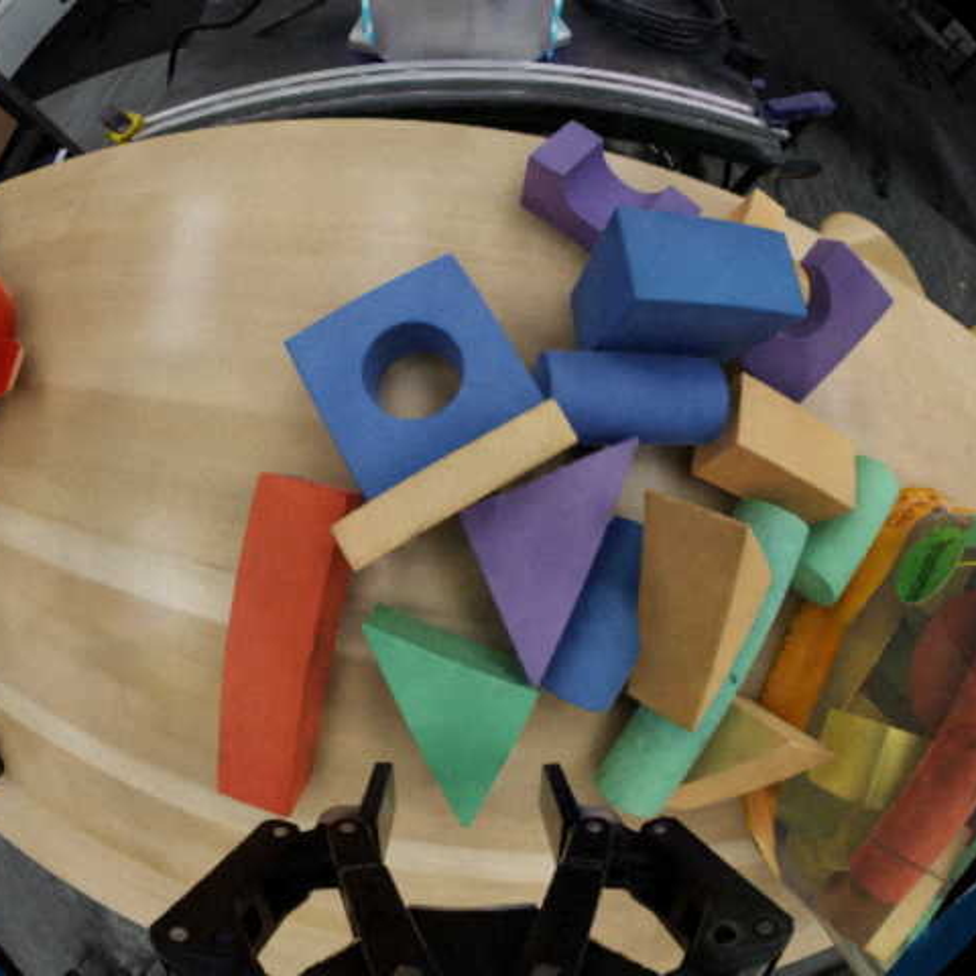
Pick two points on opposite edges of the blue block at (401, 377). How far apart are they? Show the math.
True size ~ 7.5 cm
Edges: (323, 422), (498, 322)
Size in pixels = sqrt((498 - 323)**2 + (422 - 322)**2) = 202 px
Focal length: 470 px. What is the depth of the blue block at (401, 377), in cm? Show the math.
Distance = focal length * true size / size in pixels = 470 * 7.5 / 202 = 17.5 cm
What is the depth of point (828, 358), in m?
0.159
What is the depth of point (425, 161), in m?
0.211
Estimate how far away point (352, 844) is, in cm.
9.7
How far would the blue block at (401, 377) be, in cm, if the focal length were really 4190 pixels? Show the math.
Distance = focal length * true size / size in pixels = 4190 * 7.5 / 202 = 155.6 cm
